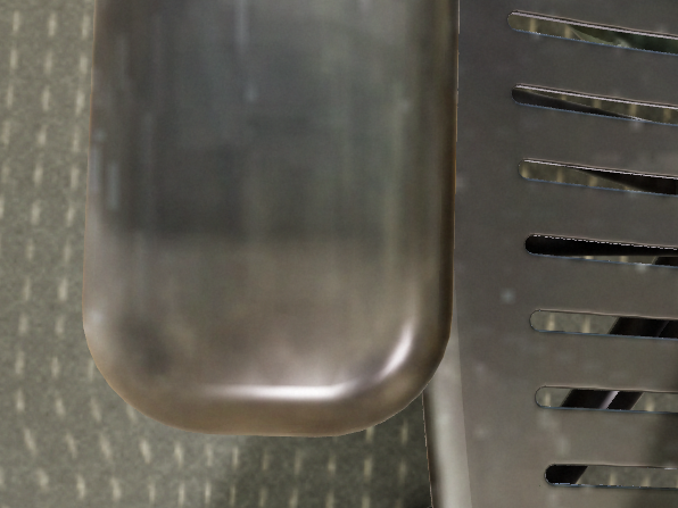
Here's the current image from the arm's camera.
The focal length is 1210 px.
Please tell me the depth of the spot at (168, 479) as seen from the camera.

87.4 centimetres

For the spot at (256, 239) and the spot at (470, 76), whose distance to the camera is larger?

The spot at (470, 76)

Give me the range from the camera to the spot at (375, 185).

16.6 centimetres

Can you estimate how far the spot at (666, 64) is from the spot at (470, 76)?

7.8 centimetres

